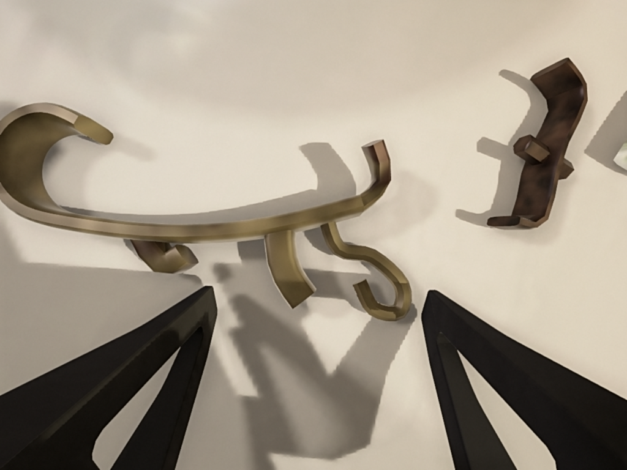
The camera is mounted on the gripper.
farther from camera (the point at column 564, row 434 vs the point at column 190, row 342): point at column 190, row 342
the point at column 160, row 437 camera depth (cm): 9
distance from camera to the point at column 521, row 215 (cm): 12
camera depth of the brass hook near column 21, row 147 (cm): 11
the dark brown bracket near column 558, row 128 depth from viewpoint (cm): 11
camera depth of the point at column 558, row 163 (cm): 11
the point at column 288, row 243 range from camera (cm): 11
